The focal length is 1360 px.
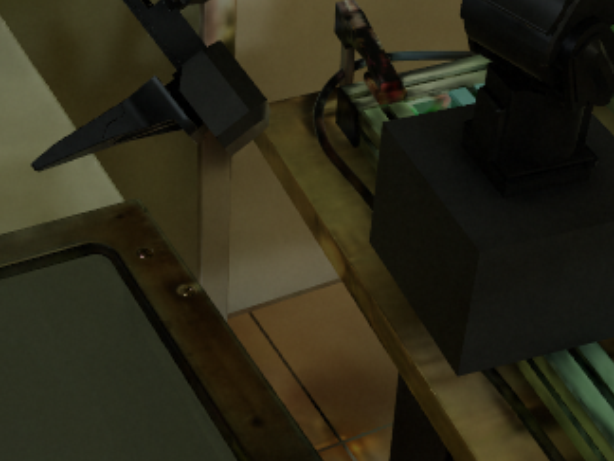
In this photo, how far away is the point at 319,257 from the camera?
2132mm

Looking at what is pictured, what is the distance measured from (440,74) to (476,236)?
35.5 centimetres

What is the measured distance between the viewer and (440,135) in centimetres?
92.6

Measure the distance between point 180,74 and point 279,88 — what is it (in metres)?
1.281

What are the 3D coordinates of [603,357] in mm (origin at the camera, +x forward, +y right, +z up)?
(933, 195, -84)

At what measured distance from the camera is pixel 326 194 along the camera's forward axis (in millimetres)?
1117

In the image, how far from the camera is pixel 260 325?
6.867 ft

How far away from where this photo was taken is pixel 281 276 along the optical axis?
2116 mm

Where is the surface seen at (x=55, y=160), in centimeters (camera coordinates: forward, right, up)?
(59.8, -11.2, 3.1)

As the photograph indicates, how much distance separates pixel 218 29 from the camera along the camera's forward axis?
171.7 cm

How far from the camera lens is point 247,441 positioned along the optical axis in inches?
24.58

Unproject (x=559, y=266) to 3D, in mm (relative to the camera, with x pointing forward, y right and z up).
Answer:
(877, 157, -22)

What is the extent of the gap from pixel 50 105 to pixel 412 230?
0.858ft

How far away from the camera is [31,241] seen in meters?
0.718

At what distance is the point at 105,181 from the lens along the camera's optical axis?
0.867 metres
